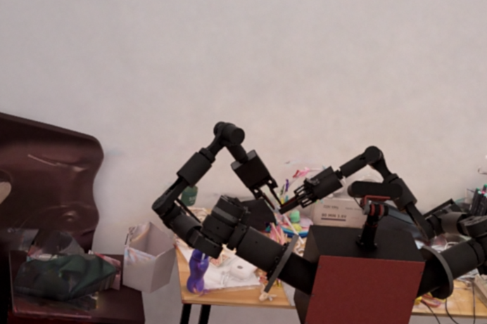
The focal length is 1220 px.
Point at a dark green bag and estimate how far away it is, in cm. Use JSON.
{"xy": [64, 268], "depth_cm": 431.6}
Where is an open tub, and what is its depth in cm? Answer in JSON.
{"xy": [148, 252], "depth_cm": 459.6}
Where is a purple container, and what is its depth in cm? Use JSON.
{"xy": [200, 265], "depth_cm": 407.2}
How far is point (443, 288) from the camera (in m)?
3.603
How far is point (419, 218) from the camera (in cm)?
403.4
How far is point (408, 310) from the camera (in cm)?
356.0
